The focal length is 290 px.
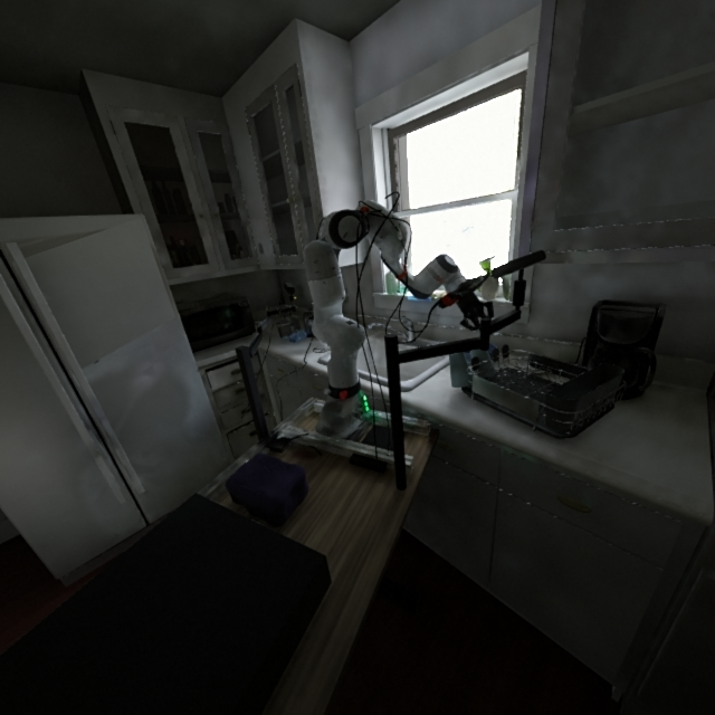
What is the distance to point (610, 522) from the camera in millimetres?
772

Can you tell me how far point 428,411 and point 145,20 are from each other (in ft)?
6.467

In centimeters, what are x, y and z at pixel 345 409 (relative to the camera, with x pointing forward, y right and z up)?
(102.8, -4.1, -18.3)

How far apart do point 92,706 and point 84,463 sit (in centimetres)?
135.9

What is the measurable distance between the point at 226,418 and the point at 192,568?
5.053 ft

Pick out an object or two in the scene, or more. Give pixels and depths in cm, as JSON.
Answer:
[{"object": "dish rack", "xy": [487, 391], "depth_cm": 99.2}]

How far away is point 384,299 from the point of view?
188.3 centimetres

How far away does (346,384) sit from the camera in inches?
40.94

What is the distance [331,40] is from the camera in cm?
142.4

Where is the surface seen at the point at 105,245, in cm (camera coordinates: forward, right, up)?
(132.0, -113.8, 50.7)

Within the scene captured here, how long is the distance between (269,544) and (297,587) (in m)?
0.120

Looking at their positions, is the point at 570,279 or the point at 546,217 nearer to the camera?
the point at 546,217

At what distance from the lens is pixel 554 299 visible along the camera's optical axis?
1237mm

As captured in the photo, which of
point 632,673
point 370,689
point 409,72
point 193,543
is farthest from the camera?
point 409,72

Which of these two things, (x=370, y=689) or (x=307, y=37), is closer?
(x=370, y=689)

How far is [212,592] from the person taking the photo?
56.7 cm

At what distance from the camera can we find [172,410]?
165.1 centimetres

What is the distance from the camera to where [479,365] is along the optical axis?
115.7 centimetres
